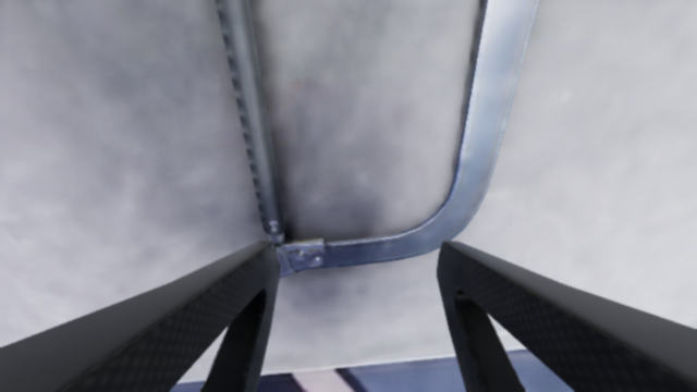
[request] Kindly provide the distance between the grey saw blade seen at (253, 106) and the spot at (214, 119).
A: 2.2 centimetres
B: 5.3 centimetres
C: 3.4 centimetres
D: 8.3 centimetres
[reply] A: 2.2 centimetres
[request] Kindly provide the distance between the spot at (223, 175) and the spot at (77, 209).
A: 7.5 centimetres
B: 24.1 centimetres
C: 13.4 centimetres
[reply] A: 7.5 centimetres
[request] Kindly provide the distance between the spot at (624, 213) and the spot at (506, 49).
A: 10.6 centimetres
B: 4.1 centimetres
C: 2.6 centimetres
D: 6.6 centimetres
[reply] A: 10.6 centimetres
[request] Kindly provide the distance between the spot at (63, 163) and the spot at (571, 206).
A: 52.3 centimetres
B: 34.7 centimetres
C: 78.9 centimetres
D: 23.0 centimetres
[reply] D: 23.0 centimetres
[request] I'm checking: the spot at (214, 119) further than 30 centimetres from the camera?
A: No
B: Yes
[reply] A: No
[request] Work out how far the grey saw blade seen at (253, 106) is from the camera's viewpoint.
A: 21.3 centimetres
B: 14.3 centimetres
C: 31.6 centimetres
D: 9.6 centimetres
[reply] D: 9.6 centimetres
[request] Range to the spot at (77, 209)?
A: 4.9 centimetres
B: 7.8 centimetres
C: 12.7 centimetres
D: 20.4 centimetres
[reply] C: 12.7 centimetres
